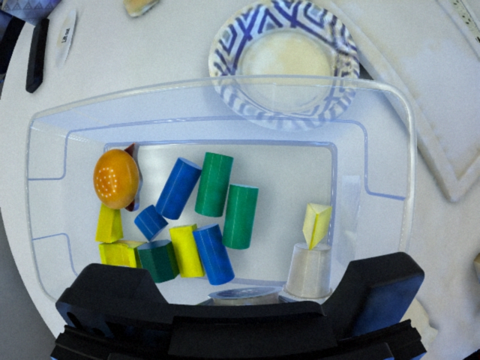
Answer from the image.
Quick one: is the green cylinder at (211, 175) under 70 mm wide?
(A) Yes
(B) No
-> (A) Yes
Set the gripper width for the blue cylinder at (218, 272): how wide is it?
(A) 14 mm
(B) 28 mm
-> (B) 28 mm
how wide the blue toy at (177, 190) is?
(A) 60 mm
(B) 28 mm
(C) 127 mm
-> (B) 28 mm
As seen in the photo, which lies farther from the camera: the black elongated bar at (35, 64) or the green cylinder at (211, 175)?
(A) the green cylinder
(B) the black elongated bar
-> (B) the black elongated bar
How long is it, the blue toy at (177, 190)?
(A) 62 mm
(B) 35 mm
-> (A) 62 mm
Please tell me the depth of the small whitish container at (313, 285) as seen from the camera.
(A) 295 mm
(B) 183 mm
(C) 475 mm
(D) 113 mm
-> (B) 183 mm
